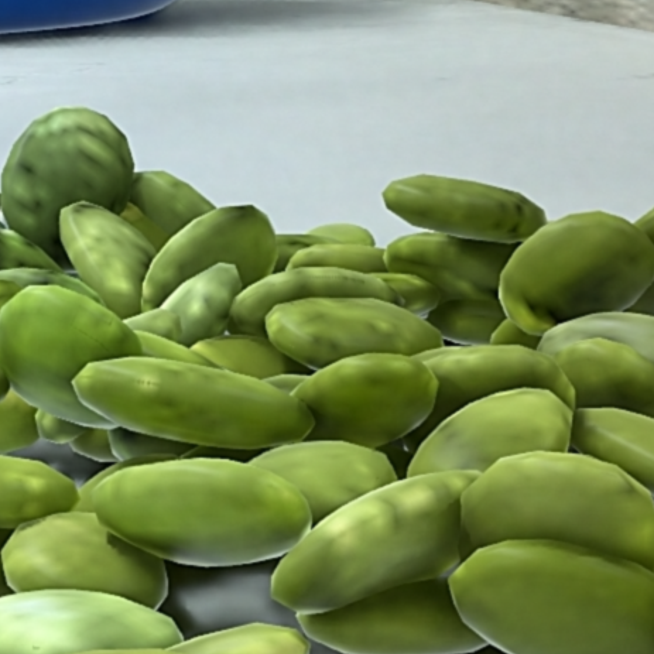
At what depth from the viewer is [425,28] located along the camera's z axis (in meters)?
0.784

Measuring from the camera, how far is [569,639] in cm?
21.0

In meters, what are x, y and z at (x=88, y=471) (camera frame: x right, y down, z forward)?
(-0.030, 0.018, 0.297)

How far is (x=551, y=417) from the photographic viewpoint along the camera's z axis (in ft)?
0.807

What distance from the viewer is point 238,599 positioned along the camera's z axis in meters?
0.248

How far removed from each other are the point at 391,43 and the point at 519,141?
0.213 m

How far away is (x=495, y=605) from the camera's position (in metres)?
0.209

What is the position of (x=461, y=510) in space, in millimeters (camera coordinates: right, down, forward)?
(12, 17, 215)

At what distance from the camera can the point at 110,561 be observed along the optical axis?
9.16 inches

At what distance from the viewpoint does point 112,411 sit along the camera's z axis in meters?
0.254

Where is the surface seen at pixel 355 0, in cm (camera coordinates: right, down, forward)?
(1.1, -12.3, 89.0)

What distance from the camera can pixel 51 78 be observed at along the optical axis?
70.0 centimetres

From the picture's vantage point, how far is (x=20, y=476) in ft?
0.793
